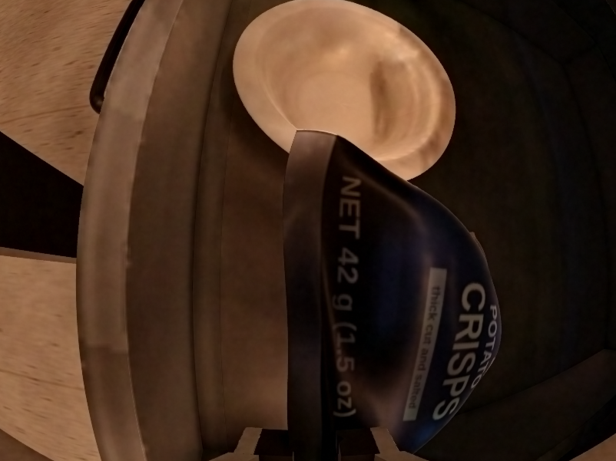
Does the spot at pixel x=353, y=265 lie farther from the camera than the spot at pixel x=383, y=67? Reply YES or NO.
NO.
I want to know how far the spot at pixel x=174, y=120 is from the camera. In mm, please. Just the number.
115
From this vantage point, how far off is the spot at pixel x=562, y=278? In mm, please. Just the number.
242
What distance separates the blue chip bag at x=366, y=287 from the camera? In mm, please. Just the number.
77
Say which is more distant from the camera: the spot at pixel x=285, y=386 or the spot at pixel x=325, y=364.
spot at pixel x=285, y=386
Estimate depth: the spot at pixel x=402, y=423. In mm, please. Just the number.
75
